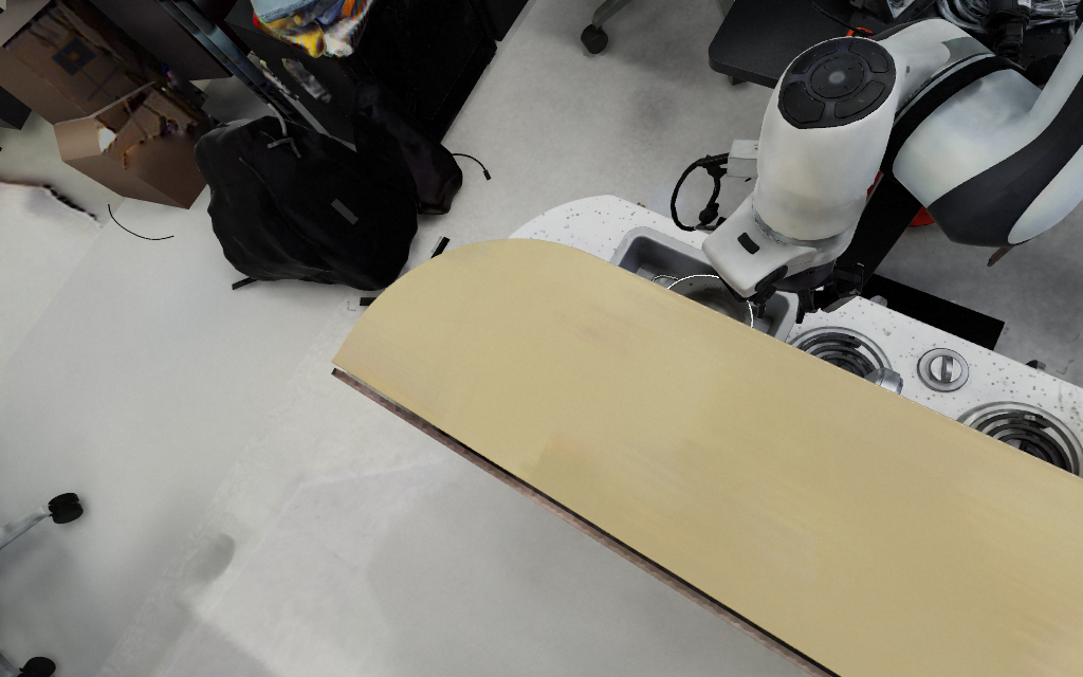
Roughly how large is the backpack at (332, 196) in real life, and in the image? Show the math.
True span ≈ 45.2 cm
Endpoints: (210, 195), (411, 197)
Span in the image = √((411 - 210)² + (197 - 195)²) = 201 px
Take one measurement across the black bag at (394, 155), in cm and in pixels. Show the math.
True span ≈ 16.3 cm
Endpoints: (373, 175), (424, 127)
Span in the image = √((424 - 373)² + (175 - 127)²) = 70 px
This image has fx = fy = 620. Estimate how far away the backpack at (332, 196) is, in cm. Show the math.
Depth = focal length × true span / span in the image = 620 × 45.2 / 201 = 139.4 cm
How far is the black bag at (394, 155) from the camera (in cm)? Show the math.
Depth = focal length × true span / span in the image = 620 × 16.3 / 70 = 144.4 cm
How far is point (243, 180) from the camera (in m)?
1.328
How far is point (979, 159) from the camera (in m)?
0.404
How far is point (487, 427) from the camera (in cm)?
40.8
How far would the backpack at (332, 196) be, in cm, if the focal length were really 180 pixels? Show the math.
Depth = focal length × true span / span in the image = 180 × 45.2 / 201 = 40.5 cm
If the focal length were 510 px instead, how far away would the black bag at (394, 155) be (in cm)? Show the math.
Depth = focal length × true span / span in the image = 510 × 16.3 / 70 = 118.8 cm
